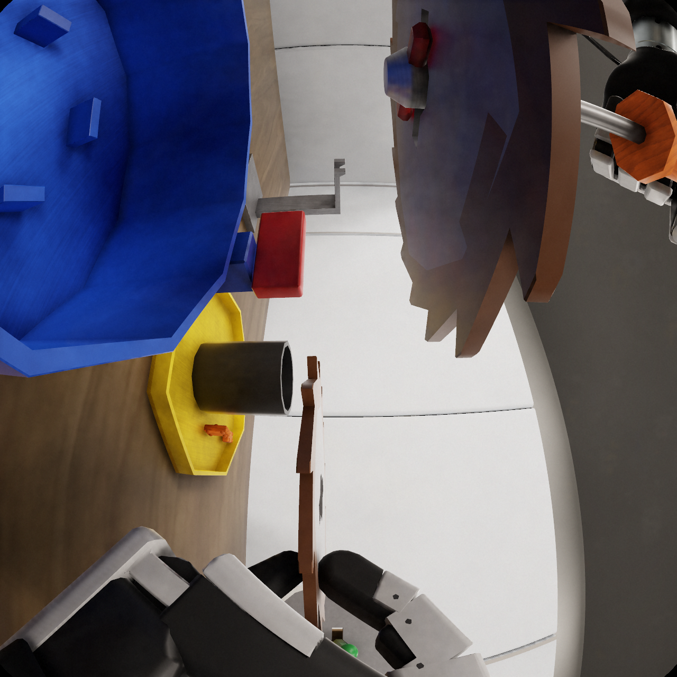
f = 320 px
**camera to the small brown-rimmed blade at (311, 399) distance pls
(in metres)**
0.108 metres

**camera to pixel (254, 382) distance pls
(in metres)**
0.246 metres

**camera to pixel (444, 340) distance pls
(in metres)**
0.522 metres

